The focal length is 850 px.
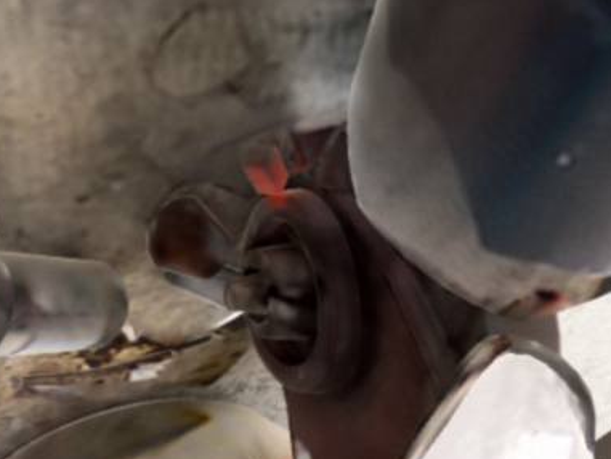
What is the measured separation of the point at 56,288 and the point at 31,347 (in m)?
0.015

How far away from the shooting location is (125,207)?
23.5 cm

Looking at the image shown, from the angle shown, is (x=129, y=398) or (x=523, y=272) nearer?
(x=523, y=272)

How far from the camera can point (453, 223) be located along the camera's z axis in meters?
0.171

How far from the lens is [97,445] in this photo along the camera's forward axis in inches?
11.23

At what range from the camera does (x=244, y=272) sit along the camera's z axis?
0.785 feet

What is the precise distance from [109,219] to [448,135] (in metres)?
0.111

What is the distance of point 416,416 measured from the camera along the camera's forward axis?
0.665ft

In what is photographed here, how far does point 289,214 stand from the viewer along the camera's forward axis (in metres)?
0.230

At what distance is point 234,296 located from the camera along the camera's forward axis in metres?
0.228

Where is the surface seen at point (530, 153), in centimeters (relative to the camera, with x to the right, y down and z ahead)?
(4.0, -1.4, 15.5)

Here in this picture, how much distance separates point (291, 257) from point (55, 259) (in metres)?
0.062

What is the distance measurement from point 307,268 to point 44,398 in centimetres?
11.8

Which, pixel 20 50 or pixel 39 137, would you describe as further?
pixel 39 137

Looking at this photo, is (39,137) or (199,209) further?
(199,209)

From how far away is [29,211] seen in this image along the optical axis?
8.75 inches

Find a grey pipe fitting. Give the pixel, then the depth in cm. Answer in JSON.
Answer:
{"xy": [47, 299], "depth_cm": 20.2}

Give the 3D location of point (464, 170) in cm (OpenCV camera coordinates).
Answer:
(3.0, -1.1, 16.4)
